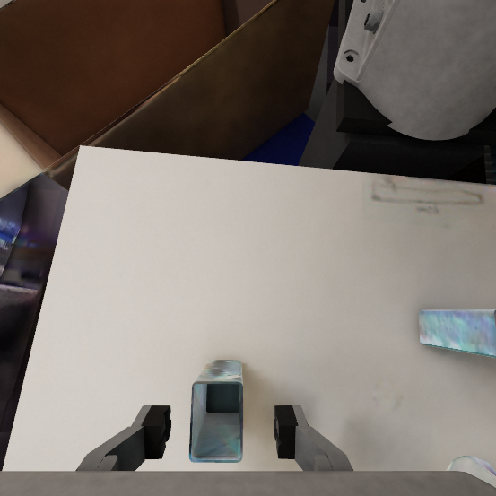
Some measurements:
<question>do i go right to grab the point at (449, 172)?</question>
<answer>yes</answer>
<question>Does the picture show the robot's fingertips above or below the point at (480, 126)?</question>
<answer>below</answer>
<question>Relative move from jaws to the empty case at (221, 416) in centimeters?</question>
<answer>left: 0.5, then down: 4.2, then forward: 5.1</answer>
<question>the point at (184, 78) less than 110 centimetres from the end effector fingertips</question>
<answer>yes</answer>
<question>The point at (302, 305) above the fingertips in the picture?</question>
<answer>yes</answer>
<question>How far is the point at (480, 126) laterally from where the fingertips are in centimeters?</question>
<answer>right: 24.4</answer>
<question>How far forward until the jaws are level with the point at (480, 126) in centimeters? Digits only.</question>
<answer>12.6</answer>
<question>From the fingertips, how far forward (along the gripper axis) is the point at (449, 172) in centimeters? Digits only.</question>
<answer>17.5</answer>
